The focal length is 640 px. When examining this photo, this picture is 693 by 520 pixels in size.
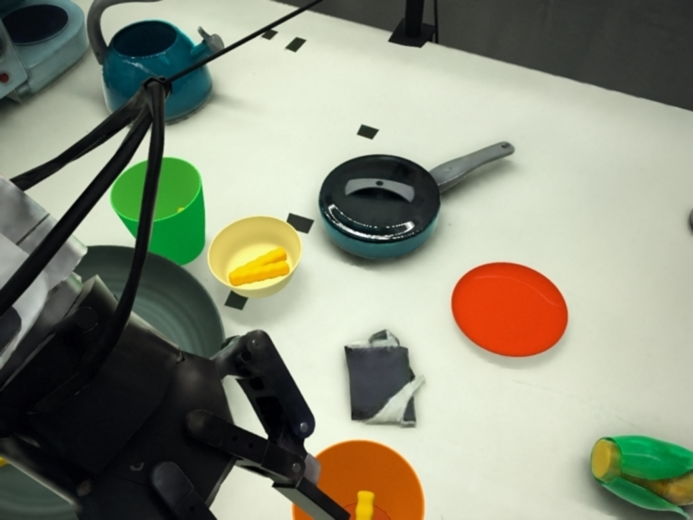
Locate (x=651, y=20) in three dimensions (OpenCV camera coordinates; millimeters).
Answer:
(506, -397, 1063)

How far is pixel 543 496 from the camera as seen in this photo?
17.90 inches

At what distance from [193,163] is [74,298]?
455 mm

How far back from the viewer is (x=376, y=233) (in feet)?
1.86

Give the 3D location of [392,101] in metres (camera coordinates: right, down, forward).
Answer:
(0.053, -0.180, 0.729)

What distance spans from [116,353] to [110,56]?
0.54 metres

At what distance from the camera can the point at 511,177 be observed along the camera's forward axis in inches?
25.54

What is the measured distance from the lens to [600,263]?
0.58m

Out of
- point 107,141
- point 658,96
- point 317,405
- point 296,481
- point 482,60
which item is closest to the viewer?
point 296,481

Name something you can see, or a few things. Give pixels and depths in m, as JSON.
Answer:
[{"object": "frying pan", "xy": [367, 212], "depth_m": 0.579}, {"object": "yellow stick", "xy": [253, 273], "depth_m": 0.555}, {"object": "red plate", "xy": [500, 298], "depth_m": 0.553}, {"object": "dark crumpled rectangle", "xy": [390, 388], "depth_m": 0.504}]

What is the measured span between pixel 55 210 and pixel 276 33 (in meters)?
0.36

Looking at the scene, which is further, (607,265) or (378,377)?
(607,265)

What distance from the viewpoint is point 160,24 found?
73.3 centimetres

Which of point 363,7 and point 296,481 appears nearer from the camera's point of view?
point 296,481

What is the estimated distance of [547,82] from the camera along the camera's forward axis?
2.423ft

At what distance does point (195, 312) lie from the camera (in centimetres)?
54.1

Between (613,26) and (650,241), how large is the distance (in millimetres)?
666

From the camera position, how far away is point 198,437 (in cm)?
27.2
